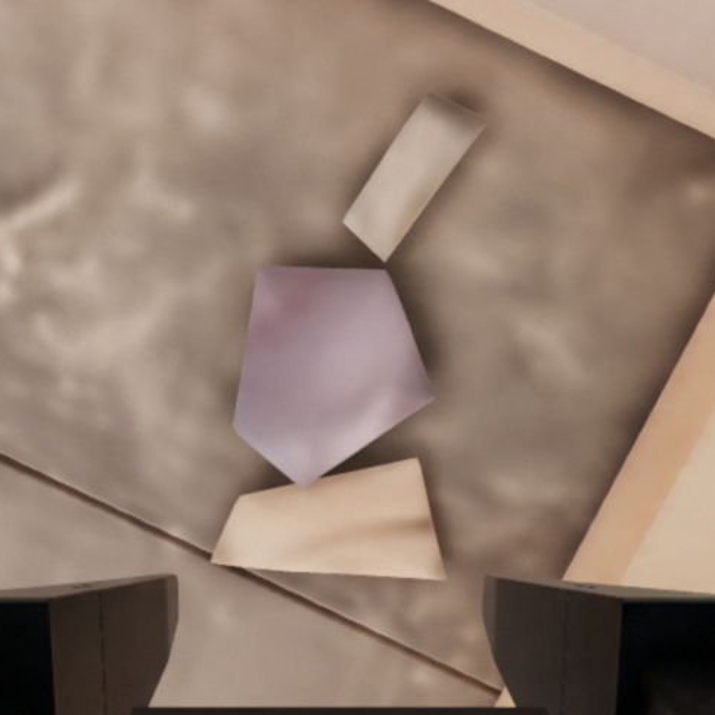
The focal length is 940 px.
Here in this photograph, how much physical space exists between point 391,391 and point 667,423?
6.3 cm

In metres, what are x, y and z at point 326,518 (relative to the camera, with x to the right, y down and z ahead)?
(-0.008, 0.039, 0.228)

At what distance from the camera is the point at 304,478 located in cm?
22.5

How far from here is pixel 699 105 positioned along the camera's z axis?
7.71 inches

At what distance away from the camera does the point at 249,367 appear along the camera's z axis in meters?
0.220

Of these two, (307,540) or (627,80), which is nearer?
(627,80)

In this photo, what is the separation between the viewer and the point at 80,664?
0.474 ft

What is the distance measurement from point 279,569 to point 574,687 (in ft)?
0.313

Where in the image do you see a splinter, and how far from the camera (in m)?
[410, 185], 0.214 m

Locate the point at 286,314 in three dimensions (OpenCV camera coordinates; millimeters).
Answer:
(-16, -10, 216)

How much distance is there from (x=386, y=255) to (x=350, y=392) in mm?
33

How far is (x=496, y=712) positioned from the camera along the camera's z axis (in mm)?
108

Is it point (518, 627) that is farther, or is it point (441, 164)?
point (441, 164)

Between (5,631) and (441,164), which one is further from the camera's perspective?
(441,164)

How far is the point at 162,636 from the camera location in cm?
18.8

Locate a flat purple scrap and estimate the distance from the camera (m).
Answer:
(316,348), 0.217 m

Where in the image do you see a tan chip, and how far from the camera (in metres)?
(330, 540), 0.229 metres

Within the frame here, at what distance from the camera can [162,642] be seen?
188 mm

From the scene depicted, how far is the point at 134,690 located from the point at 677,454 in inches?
4.81

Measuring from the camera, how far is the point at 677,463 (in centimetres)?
20.4
